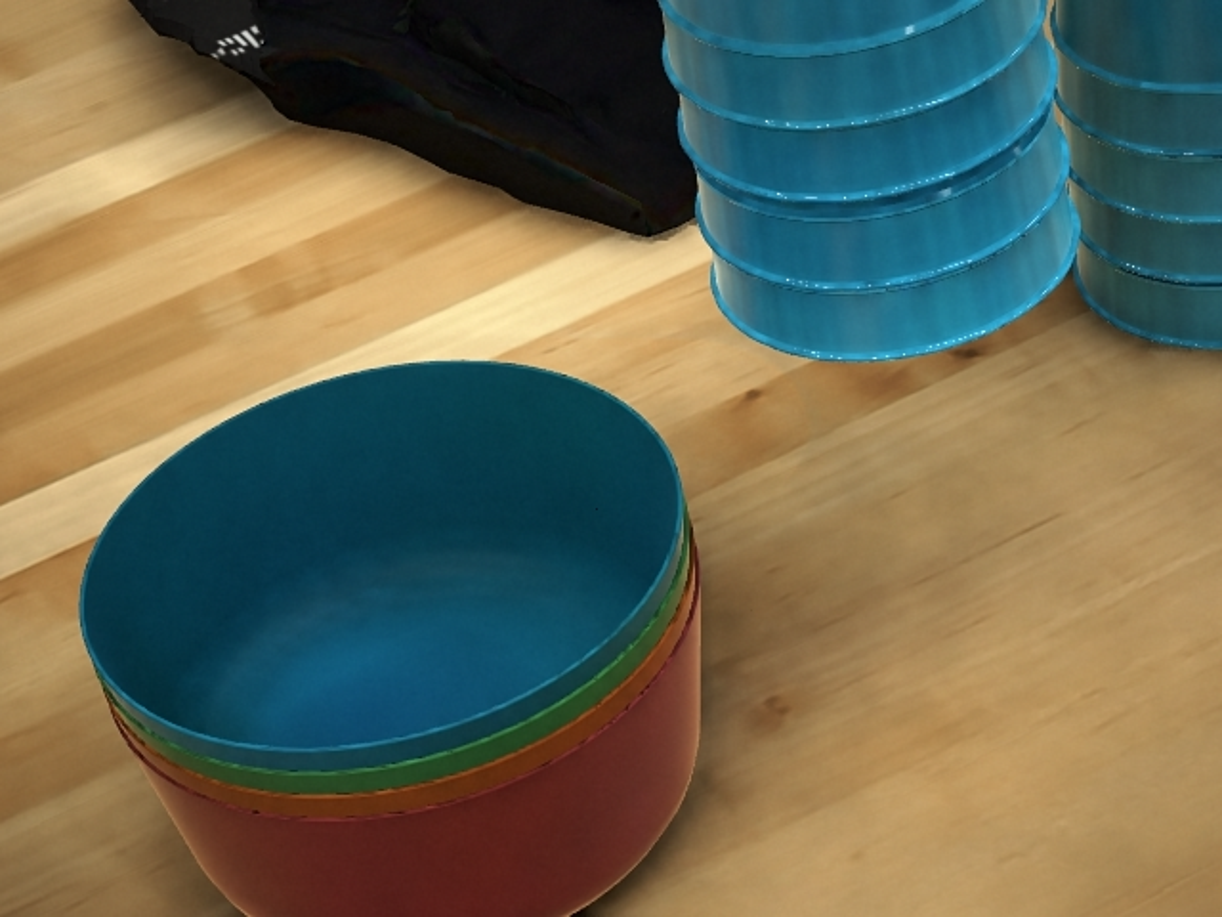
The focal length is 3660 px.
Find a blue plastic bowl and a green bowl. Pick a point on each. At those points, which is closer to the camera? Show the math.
Blue plastic bowl: at (377, 499), depth ≈ 75.6 cm
Green bowl: at (627, 661), depth ≈ 66.8 cm
Depths: 66.8 < 75.6
Closer: green bowl
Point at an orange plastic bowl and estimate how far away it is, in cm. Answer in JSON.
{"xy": [321, 805], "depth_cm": 66.0}
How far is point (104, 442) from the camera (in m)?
0.86
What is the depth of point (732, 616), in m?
0.77
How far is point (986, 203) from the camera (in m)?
0.69
